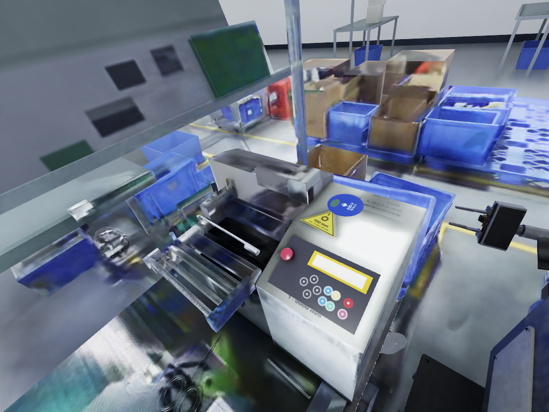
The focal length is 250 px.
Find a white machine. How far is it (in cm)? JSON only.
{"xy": [264, 243], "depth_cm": 55.6}
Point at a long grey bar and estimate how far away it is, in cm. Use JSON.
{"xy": [271, 361], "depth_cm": 55.5}
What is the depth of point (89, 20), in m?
0.507
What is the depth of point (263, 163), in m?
0.551
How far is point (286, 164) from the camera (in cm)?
59.8
